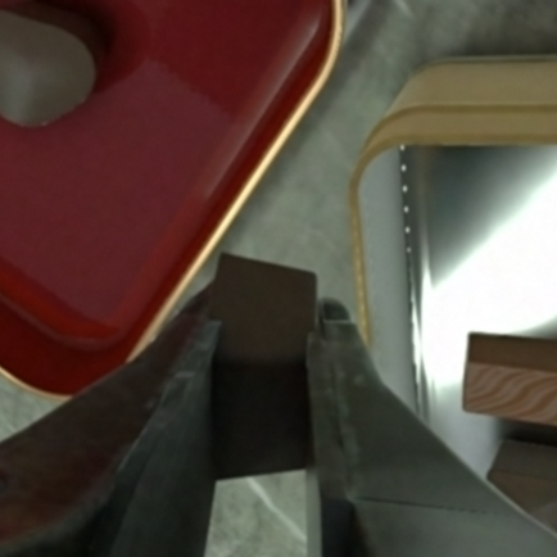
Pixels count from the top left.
the surface at (45, 443) depth from viewpoint:
0.084 meters
depth order the surface at (107, 42) vs the surface at (526, 116) - farther:
The surface at (107, 42)
3D dist the surface at (526, 116) to the surface at (317, 41):
0.064 meters
line length the surface at (45, 443) to the surface at (334, 119):
0.147 meters
the surface at (26, 352) vs the surface at (334, 119) nearer:
The surface at (334, 119)
